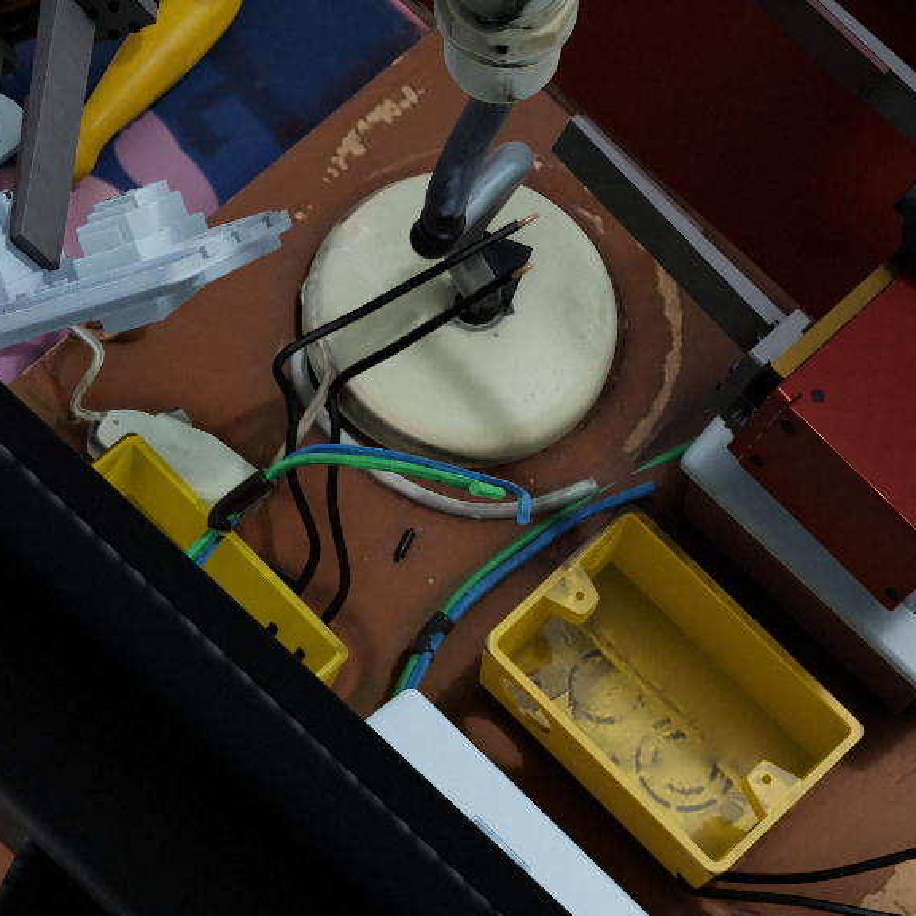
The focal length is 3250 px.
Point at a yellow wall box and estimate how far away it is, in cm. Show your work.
Pixel: (611, 660)
Opposite edges: (546, 579), (782, 814)
Apparent span = √((782 − 546)² + (814 − 579)²) = 333 px
Real span ≈ 10.9 cm
Depth = focal length × real span / apparent span = 3250 × 10.9 / 333 = 106.4 cm
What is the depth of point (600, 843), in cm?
110.1
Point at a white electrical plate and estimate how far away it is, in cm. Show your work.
Pixel: (13, 294)
Opposite edges: (102, 201), (122, 330)
Apparent span = √((122 − 102)² + (330 − 201)²) = 131 px
Real span ≈ 4.0 cm
Depth = focal length × real span / apparent span = 3250 × 4.0 / 131 = 99.2 cm
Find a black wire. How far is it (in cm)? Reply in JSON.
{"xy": [481, 294], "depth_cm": 103.1}
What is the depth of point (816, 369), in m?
1.001
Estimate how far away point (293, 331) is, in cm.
116.7
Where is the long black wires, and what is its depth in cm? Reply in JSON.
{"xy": [772, 880], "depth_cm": 107.4}
